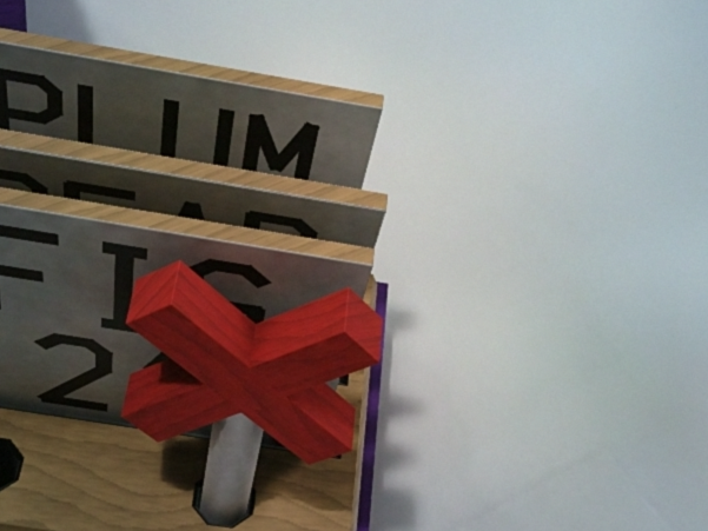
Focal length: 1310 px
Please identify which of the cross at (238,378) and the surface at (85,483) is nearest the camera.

The cross at (238,378).

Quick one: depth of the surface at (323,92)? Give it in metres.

0.313 m.

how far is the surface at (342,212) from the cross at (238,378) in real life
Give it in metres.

0.045 m.

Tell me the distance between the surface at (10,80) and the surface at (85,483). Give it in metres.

0.103 m.

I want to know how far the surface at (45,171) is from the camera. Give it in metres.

0.294 m.

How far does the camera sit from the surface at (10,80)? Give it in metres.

0.315 m.

